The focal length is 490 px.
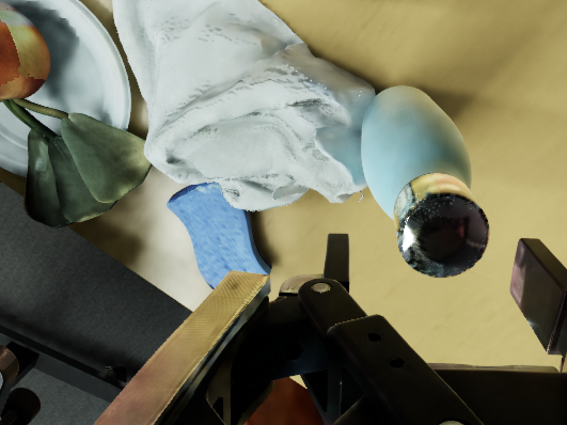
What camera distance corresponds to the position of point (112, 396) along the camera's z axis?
1474 millimetres

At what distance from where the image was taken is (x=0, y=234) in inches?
56.64

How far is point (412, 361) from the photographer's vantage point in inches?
3.37

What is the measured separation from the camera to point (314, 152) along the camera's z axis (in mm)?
400

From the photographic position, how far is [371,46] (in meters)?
0.414

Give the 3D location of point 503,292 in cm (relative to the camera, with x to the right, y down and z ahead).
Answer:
(22.8, 8.2, 47.1)

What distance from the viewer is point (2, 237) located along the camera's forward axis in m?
1.441

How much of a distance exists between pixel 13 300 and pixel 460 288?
1.410 m

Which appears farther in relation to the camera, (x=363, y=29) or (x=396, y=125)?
(x=363, y=29)

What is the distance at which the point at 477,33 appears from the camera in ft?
1.297

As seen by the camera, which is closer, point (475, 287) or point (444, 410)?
point (444, 410)

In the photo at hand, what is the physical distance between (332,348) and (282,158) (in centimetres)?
32.3

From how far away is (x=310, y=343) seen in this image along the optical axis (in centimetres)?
12.0

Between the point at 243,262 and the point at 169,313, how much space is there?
3.403ft

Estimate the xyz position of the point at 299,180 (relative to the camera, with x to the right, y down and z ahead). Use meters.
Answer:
(0.016, -0.026, 0.410)

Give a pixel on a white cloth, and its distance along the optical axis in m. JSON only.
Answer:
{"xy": [250, 119], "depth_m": 0.396}

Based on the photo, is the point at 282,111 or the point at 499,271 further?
the point at 499,271

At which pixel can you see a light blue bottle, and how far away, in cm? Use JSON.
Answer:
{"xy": [405, 145], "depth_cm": 24.6}

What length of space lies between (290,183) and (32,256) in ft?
4.107
